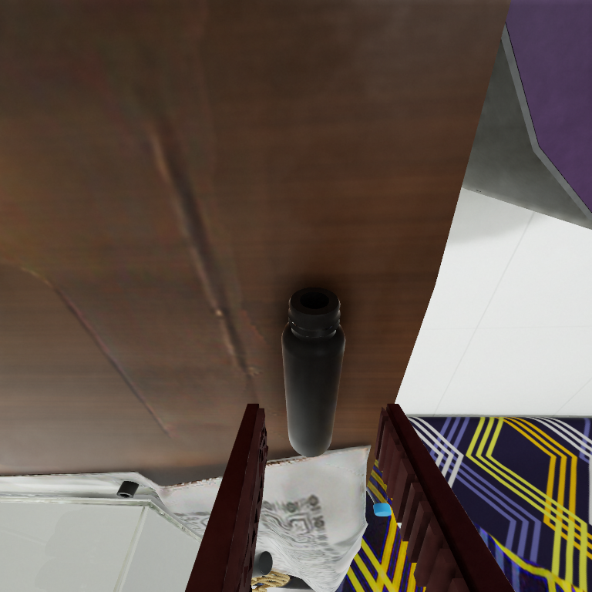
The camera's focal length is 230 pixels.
Operator: From where the camera stands, is the spot at pixel (294,517) or the black bottle at (313,326) closer?
Robot: The black bottle at (313,326)
Operator: What depth would a depth sensor at the camera report for the spot at pixel (516,145)? A rough figure will do.
Robot: Approximately 15 cm
Operator: At what distance from the camera does the spot at pixel (497,468) appear? A rough figure will do.
Robot: Approximately 70 cm
Operator: What's the camera depth reading for the spot at pixel (310,515)? A rough figure will do.
Robot: Approximately 17 cm
Operator: Work out how far the spot at pixel (364,561) is from the camera's viewpoint. A rough figure will do.
Robot: Approximately 56 cm
Operator: Say the depth of the spot at pixel (549,512). A rough figure will do.
Robot: Approximately 61 cm
Operator: i need the depth for the spot at pixel (437,426)
A rough figure will do.
Robot: Approximately 78 cm
